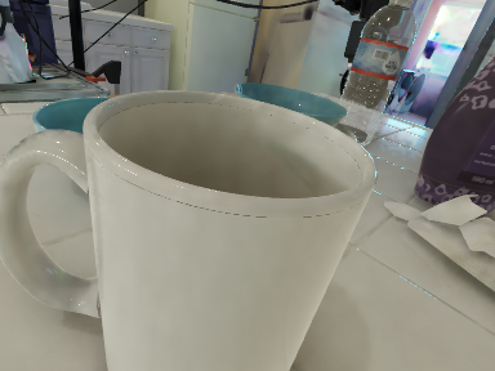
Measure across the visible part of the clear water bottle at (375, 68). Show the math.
True span ≈ 5.9 cm
Edges: (354, 59), (397, 77)
Span in the image = √((397 - 354)² + (77 - 59)²) = 47 px
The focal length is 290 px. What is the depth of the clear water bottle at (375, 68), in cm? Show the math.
Distance from the camera = focal length · true span / span in the image = 290 · 5.9 / 47 = 36.4 cm
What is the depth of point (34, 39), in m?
0.836
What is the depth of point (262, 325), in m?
0.073
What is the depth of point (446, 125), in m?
0.273
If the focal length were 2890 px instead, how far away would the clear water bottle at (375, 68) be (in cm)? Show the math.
Distance from the camera = focal length · true span / span in the image = 2890 · 5.9 / 47 = 362.8 cm
